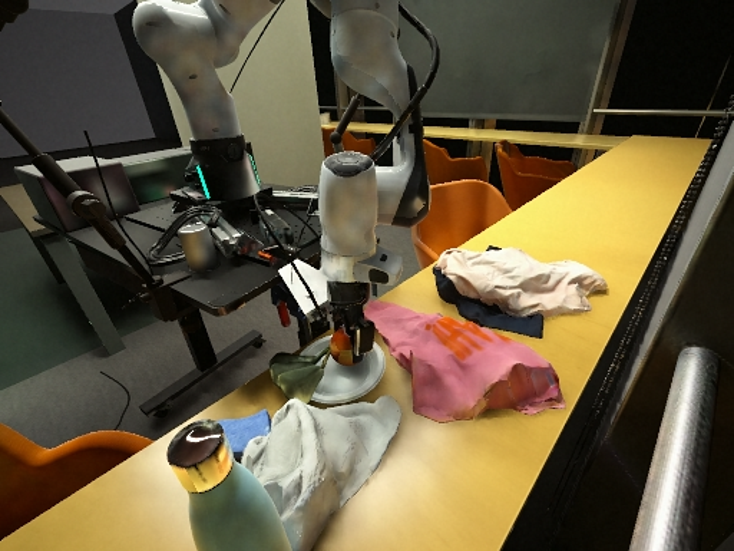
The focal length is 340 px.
Prompt: In the real world, how long is the metallic cup?
A: 4 inches
B: 1 inch
C: 2 inches
Response: A

Prompt: I'd like to know the width of the metallic cup.
A: 5 inches
B: 2 inches
Response: B

Prompt: Tell me how far it is between the dark navy clothes near 502,320 and the pink cloth near 455,382.
A: 5 inches
B: 19 inches
C: 9 inches
D: 39 inches
Response: C

